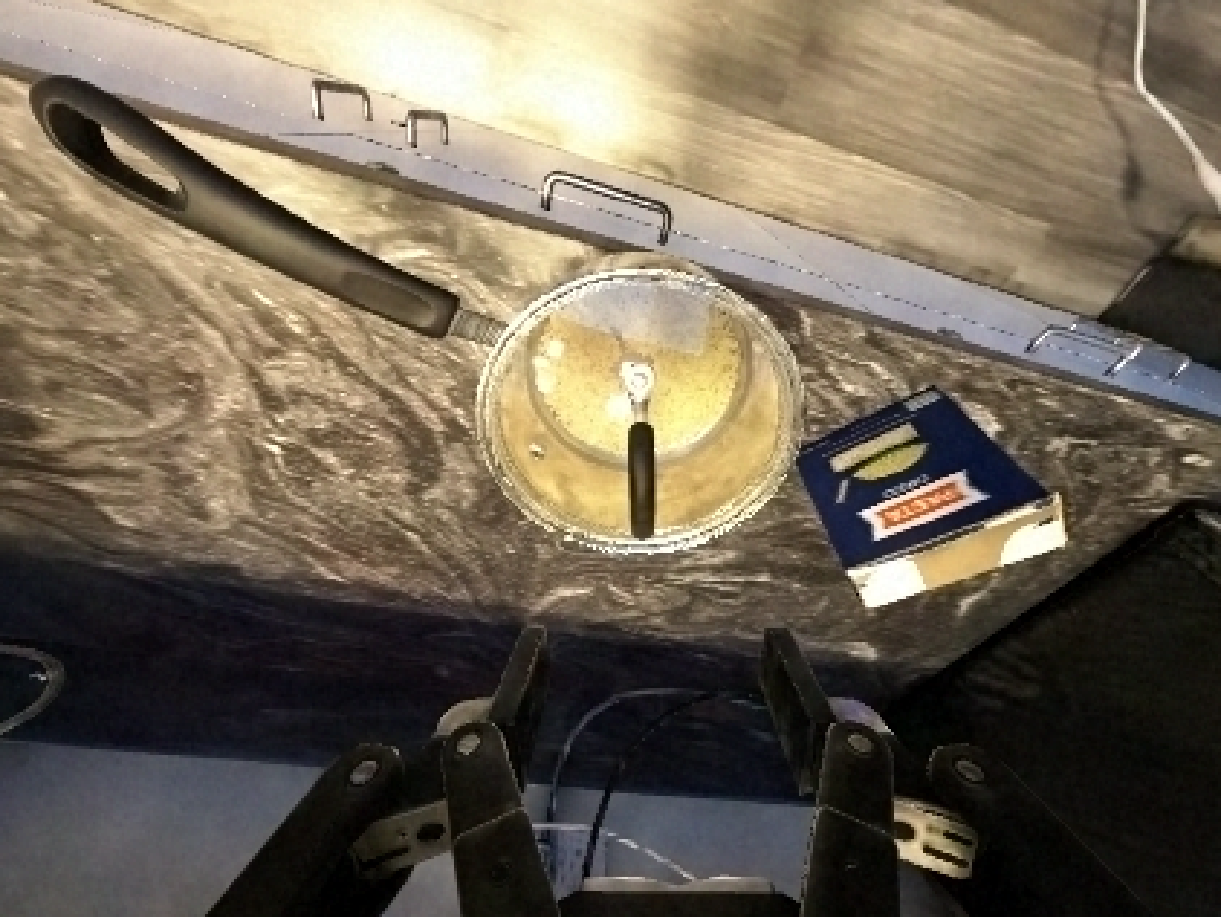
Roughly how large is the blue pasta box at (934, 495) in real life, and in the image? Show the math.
Actual size: about 13.4 cm
Endpoints: (894, 405), (971, 576)
Apparent size = sqrt((971 - 894)^2 + (576 - 405)^2) = 188 px
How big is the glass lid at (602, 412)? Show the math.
Actual size: about 16.1 cm
Endpoints: (486, 412), (794, 412)
Apparent size = 794 - 486 = 308 px
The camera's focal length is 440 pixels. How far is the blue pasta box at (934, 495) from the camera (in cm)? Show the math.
Depth = focal length * actual size / apparent size = 440 * 13.4 / 188 = 31.4 cm
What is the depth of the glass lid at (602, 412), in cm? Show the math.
Depth = focal length * actual size / apparent size = 440 * 16.1 / 308 = 23.0 cm
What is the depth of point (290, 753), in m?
0.520
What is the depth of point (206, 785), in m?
0.495
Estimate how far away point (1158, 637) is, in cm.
39.2
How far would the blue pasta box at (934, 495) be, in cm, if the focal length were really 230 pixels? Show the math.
Depth = focal length * actual size / apparent size = 230 * 13.4 / 188 = 16.4 cm
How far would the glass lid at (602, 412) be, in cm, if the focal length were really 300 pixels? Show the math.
Depth = focal length * actual size / apparent size = 300 * 16.1 / 308 = 15.7 cm
